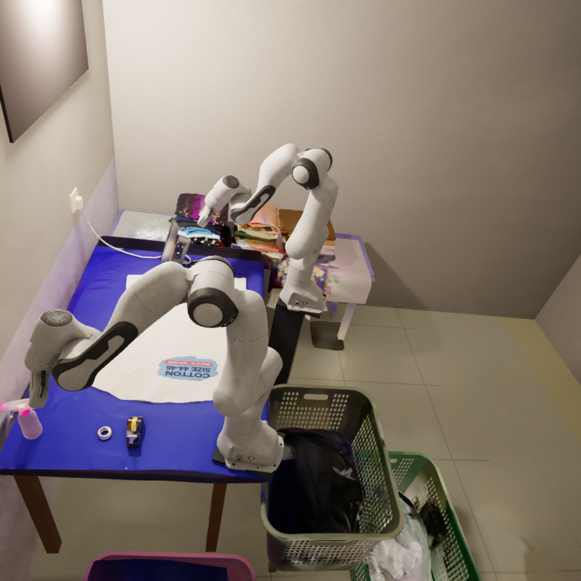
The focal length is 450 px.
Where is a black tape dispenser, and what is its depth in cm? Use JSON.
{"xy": [136, 433], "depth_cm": 145.0}
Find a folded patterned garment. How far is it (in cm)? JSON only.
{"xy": [182, 212], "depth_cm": 237.3}
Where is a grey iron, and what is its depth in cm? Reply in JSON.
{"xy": [173, 256], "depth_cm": 217.3}
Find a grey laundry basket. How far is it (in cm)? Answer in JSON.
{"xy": [350, 424], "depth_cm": 192.5}
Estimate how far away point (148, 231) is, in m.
2.477
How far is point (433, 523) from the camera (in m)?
1.927
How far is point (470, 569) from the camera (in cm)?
178.0
